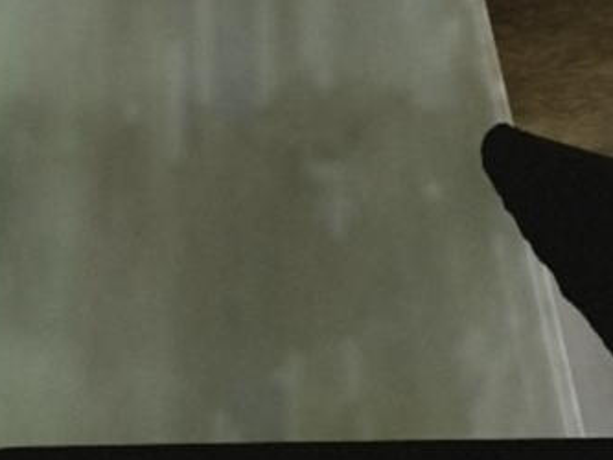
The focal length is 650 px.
**Depth estimate for point 24,230, please. (in m) Return JSON.**
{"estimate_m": 0.116}

**what's the real distance point 606,70 to point 227,282
(in m) Return JSON.**
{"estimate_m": 0.316}

**What depth would a depth sensor at the camera report for point 451,74? (in m) Return JSON.**
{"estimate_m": 0.161}

**Depth comparison between point 359,105 and point 560,243: which is farther? Return JSON.**
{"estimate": "point 359,105"}

**Please tell me the depth of point 208,310 as seen from the camera. (in m) Return JSON.**
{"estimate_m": 0.116}

**Camera-to-point 227,282 range? (in m) Return JSON.**
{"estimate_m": 0.118}

**If you measured straight from point 451,74 to point 359,105 with a ruler, what would you get? (in m) Return JSON.**
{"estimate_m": 0.033}

**From where this photo was taken, how far away is point 606,70? (in m) Return JSON.**
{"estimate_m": 0.373}

